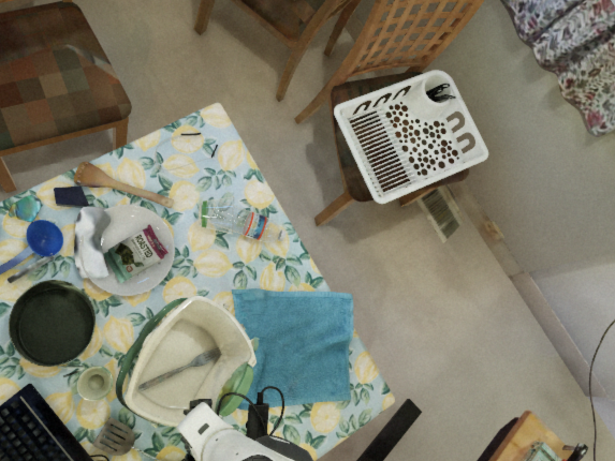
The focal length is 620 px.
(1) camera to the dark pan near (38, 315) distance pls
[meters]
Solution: 1.39
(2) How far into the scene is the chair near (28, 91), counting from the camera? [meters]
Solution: 1.77
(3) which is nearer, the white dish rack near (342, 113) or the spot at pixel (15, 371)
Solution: spot at pixel (15, 371)
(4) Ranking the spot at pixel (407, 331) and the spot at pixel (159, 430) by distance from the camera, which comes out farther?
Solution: spot at pixel (407, 331)
